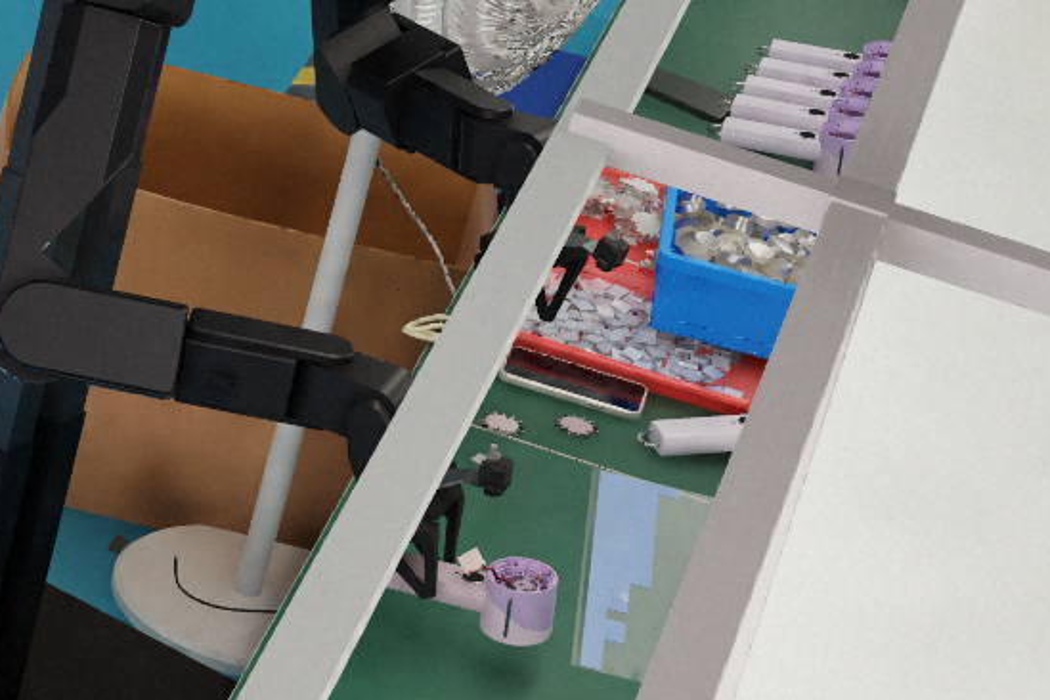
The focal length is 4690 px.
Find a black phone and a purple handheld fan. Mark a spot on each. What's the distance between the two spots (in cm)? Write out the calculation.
Black phone: at (628, 393), depth ≈ 483.1 cm
Purple handheld fan: at (505, 588), depth ≈ 420.8 cm
Gap in the image plane ≈ 22.5 cm
Depth gap = 483.1 - 420.8 = 62.3 cm
Total distance = sqrt(gap in the image plane^2 + depth gap^2) = sqrt(22.5^2 + 62.3^2) = 66.2 cm
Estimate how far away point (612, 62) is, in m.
3.078
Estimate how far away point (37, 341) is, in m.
4.142
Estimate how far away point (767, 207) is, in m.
2.951
